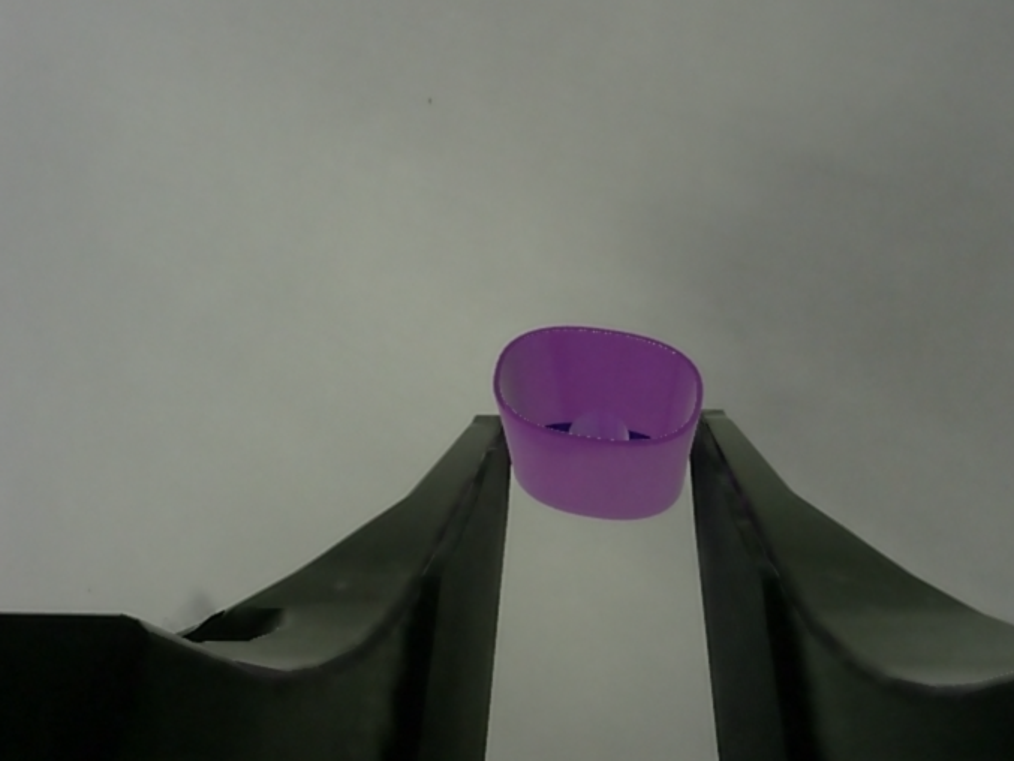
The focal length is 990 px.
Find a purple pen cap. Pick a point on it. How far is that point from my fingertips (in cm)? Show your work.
Where the fingertips would meet: pixel (599, 395), depth ≈ 14.4 cm
Purple pen cap: pixel (607, 408), depth ≈ 14.9 cm
Ahead = object depth − fingertip depth = 14.9 − 14.4 = 0.5 cm
Right of the fingertips ≈ 0.1 cm
Down from the fingertips ≈ 0.2 cm
Straight-line distance = √(ahead² + right² + down²) = √(0.5² + 0.1² + 0.2²) = 0.5 cm
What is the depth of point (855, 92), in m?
0.180
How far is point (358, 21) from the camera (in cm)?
25.5
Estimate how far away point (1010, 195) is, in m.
0.167
